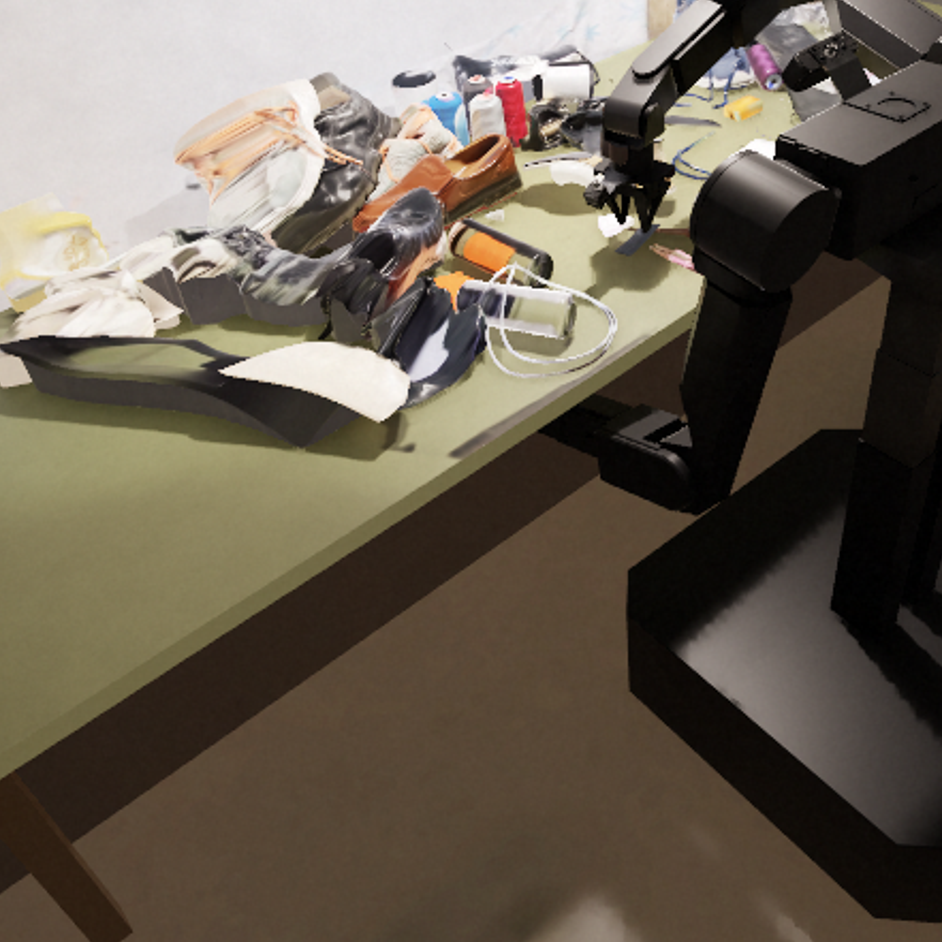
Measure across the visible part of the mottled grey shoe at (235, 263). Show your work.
Physical size ~ 13.0 cm
Endpoints: (234, 315), (236, 226)
Size in pixels = sqrt((236 - 234)**2 + (315 - 226)**2) = 89 px
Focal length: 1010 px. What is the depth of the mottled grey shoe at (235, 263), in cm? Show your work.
Depth = focal length * physical size / size in pixels = 1010 * 13.0 / 89 = 147.5 cm
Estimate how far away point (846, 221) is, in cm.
107.8
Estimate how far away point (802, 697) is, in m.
1.421
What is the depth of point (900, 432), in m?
1.245
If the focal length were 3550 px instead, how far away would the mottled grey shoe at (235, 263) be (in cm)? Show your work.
Depth = focal length * physical size / size in pixels = 3550 * 13.0 / 89 = 518.5 cm
